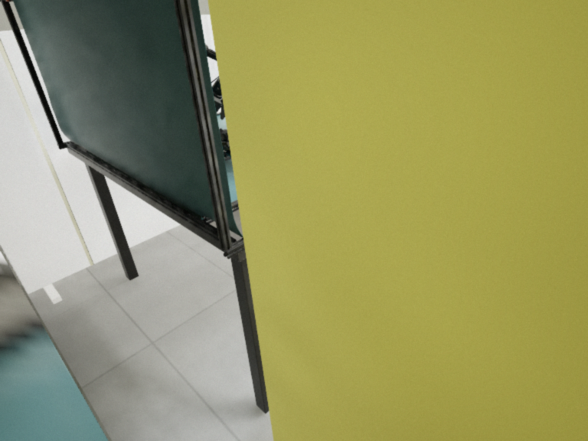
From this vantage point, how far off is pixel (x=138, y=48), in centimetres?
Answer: Approx. 82.0 cm
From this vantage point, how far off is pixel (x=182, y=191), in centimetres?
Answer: Approx. 96.8 cm
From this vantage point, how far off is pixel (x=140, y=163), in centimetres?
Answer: Approx. 109.7 cm
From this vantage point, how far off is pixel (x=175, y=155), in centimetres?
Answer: Approx. 90.4 cm
